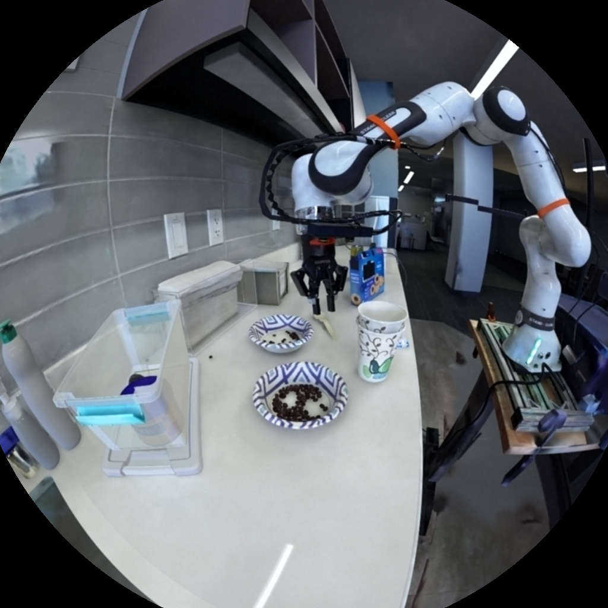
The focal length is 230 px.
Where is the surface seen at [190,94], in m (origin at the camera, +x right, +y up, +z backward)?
(-0.292, 0.539, -0.365)

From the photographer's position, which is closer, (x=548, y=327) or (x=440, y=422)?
(x=548, y=327)

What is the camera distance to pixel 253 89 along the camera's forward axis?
367mm

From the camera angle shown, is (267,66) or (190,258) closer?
(267,66)

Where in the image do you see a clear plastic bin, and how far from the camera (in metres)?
(141, 412), 0.181 metres

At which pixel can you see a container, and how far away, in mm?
[72,425], 201 mm

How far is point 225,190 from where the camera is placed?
2.215 ft

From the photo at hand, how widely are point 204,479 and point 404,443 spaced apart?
0.920ft

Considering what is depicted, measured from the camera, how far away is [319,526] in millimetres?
171

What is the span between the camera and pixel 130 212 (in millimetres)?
376

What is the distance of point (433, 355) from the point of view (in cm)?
182.6

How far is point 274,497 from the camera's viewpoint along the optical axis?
0.21 meters

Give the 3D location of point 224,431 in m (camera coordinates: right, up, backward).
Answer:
(-0.121, -0.193, -0.299)

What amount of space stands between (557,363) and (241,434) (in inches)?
32.25

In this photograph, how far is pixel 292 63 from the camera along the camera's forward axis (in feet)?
0.95

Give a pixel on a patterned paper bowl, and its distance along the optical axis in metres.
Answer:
(332, 391), 0.365 metres

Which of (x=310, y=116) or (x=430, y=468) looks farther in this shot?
(x=430, y=468)

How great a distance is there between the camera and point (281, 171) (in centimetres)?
102.6

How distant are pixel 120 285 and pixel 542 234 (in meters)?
0.97

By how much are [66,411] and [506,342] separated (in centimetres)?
100.1
